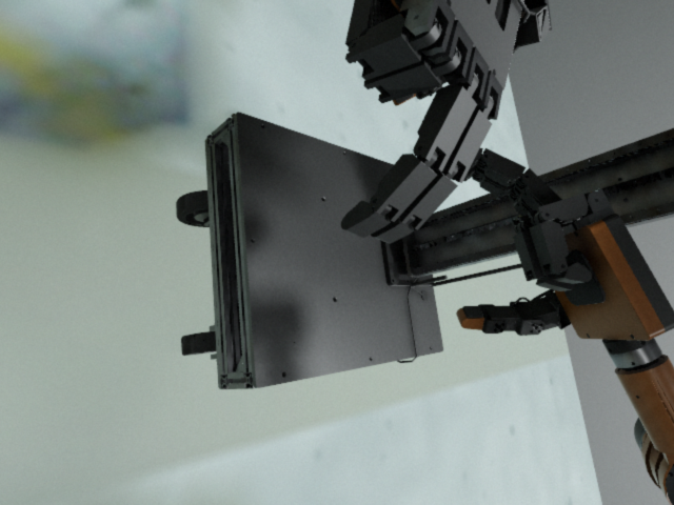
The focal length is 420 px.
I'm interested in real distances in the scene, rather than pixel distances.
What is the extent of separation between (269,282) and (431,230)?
45.1cm

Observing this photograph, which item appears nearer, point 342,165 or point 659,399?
point 659,399

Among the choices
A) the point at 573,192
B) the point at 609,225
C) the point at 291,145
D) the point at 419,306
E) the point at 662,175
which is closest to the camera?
the point at 609,225

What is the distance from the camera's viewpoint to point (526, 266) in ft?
1.418

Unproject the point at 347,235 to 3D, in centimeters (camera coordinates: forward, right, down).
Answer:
(98.0, 2.4, -4.0)

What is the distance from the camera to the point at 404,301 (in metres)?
1.072

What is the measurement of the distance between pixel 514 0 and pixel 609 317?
1.024 feet

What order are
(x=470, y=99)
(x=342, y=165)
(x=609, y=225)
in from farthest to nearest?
1. (x=342, y=165)
2. (x=609, y=225)
3. (x=470, y=99)

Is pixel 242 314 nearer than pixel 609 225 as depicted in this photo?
No

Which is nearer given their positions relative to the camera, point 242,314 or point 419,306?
point 242,314

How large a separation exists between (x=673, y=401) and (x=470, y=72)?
1.208 ft

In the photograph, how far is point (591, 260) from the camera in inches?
15.80

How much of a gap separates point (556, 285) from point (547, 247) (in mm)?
49

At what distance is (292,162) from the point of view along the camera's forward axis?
36.00 inches

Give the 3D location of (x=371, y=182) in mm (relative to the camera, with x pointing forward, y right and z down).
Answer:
(1092, 90, -183)

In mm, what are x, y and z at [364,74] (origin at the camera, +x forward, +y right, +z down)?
(311, 21, -133)

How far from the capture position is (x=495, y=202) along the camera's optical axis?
2.967 feet

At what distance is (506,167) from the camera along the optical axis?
0.469m

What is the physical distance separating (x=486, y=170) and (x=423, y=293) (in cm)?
68.0

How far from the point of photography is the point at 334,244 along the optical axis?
94.4 cm

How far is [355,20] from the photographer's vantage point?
0.308 m

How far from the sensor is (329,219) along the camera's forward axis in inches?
37.45

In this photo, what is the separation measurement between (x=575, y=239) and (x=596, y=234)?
3.0cm
